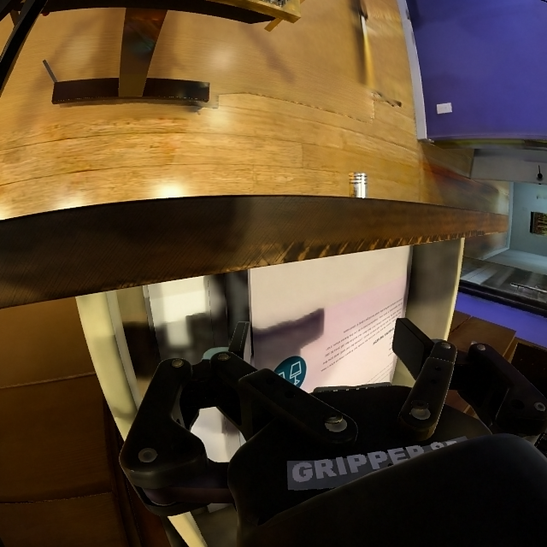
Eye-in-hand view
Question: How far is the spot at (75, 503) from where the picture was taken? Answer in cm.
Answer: About 14.2 cm.

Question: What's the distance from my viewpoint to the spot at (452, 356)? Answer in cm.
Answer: Around 9.7 cm.

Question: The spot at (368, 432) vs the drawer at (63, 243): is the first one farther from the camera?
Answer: Yes

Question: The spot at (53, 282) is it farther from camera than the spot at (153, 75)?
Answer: No

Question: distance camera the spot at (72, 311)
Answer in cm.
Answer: Its depth is about 57.6 cm.

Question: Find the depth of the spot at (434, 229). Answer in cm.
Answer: Depth: 10.4 cm.

